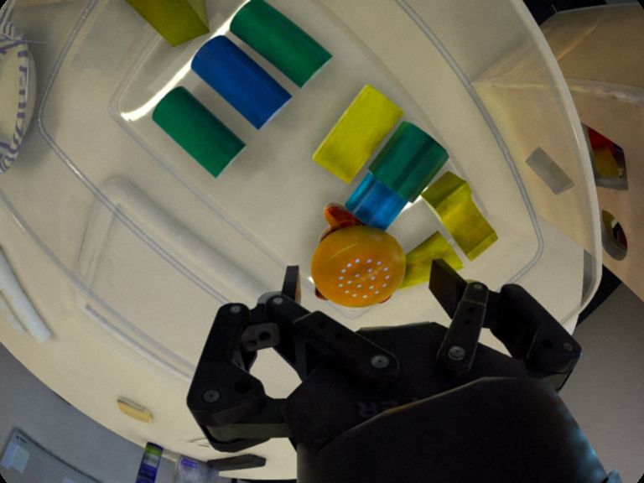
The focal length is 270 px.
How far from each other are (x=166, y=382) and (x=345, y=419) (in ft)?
1.24

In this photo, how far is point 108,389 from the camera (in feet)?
1.14

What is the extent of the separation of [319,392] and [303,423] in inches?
0.46

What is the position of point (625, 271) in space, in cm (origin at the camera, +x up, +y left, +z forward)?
(-1.9, -19.6, 9.7)

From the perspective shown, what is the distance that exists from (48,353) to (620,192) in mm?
771

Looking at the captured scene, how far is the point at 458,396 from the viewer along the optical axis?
0.129 feet

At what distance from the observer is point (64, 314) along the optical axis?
0.835 feet

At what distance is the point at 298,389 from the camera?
73mm

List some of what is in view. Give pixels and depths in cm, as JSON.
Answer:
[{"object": "yellow arch", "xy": [464, 232], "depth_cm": 18.8}, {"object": "flat yellow block", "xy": [339, 153], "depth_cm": 16.3}, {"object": "green cylinder", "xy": [173, 116], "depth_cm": 13.2}, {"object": "blue cylinder", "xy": [257, 96], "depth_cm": 13.1}, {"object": "dark green block", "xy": [409, 168], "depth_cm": 14.9}, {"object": "orange toy", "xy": [347, 281], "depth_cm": 18.9}]

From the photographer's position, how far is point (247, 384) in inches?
2.92

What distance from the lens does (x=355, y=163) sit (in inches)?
6.55

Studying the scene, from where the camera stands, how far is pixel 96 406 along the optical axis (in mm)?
405

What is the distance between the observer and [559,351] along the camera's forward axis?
0.07m

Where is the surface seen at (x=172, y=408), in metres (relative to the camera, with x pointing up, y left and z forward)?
(-0.287, 0.257, 0.360)

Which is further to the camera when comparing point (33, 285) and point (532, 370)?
point (33, 285)

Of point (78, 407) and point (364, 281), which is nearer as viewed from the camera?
point (364, 281)

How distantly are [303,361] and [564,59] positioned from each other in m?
0.20

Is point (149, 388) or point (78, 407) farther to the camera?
point (78, 407)
